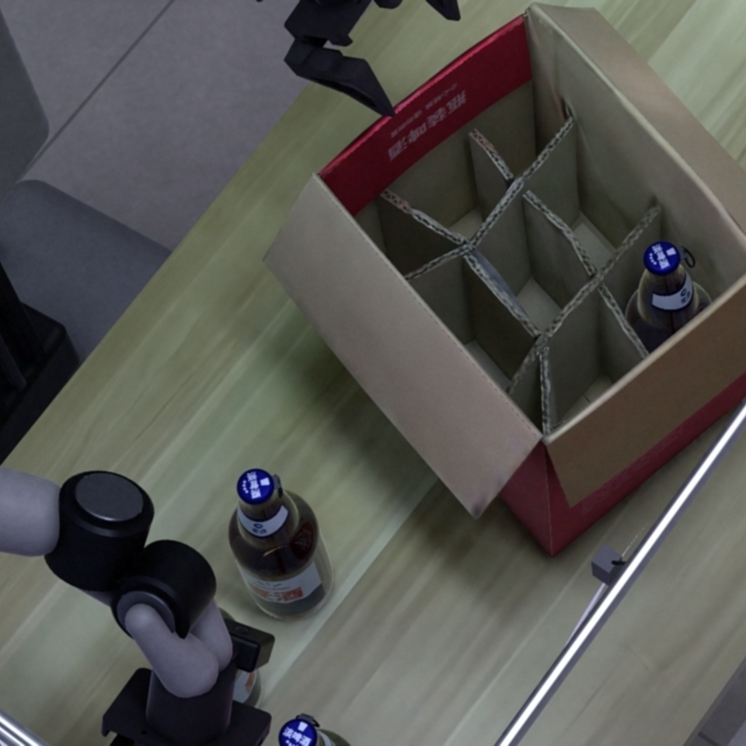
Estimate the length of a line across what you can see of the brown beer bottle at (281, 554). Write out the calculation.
Physical size ≈ 7.0 cm
Endpoints: (238, 569), (324, 540)
Apparent size = √((324 − 238)² + (569 − 540)²) = 91 px
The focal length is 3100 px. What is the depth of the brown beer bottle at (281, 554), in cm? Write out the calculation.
Depth = focal length × physical size / apparent size = 3100 × 7.0 / 91 = 238.5 cm
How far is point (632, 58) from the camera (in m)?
2.43
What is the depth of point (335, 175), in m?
2.37
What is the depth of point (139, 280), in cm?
322.8
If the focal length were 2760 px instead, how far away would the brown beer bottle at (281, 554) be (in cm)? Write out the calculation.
Depth = focal length × physical size / apparent size = 2760 × 7.0 / 91 = 212.3 cm
